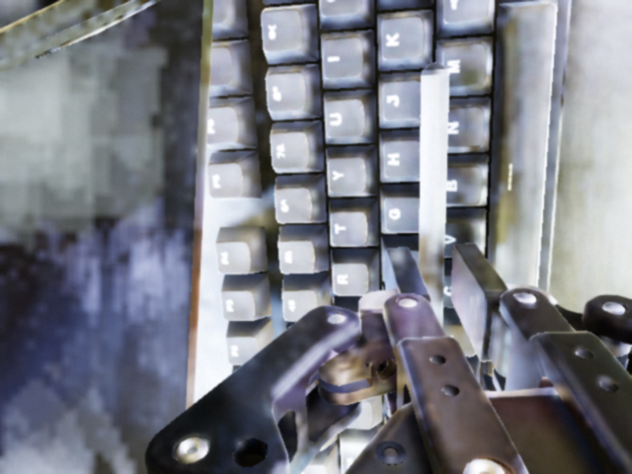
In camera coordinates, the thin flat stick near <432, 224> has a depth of 160 mm.
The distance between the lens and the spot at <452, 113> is 160 mm.
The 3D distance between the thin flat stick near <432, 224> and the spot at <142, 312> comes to 94 mm.
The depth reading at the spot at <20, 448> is 82 mm.
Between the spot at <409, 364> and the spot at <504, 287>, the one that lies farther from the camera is the spot at <504, 287>.
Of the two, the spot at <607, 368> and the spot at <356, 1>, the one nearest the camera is the spot at <607, 368>.
